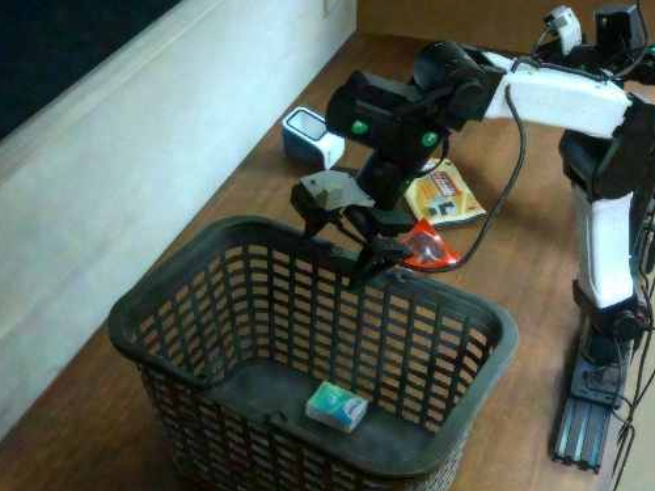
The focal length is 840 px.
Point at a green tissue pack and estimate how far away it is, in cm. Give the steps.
Pixel: (334, 406)
Edges: (311, 396), (361, 418)
Size in the image = √((361 - 311)² + (418 - 396)²) = 55 px
Actual size ≈ 7.5 cm
Distance = focal length × actual size / size in the image = 840 × 7.5 / 55 = 114.5 cm
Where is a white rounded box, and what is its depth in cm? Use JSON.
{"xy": [315, 152], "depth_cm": 170.6}
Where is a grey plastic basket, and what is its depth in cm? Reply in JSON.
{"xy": [367, 469], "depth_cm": 81.2}
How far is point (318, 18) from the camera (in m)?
1.999
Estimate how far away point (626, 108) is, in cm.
93.0
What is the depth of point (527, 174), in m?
1.690
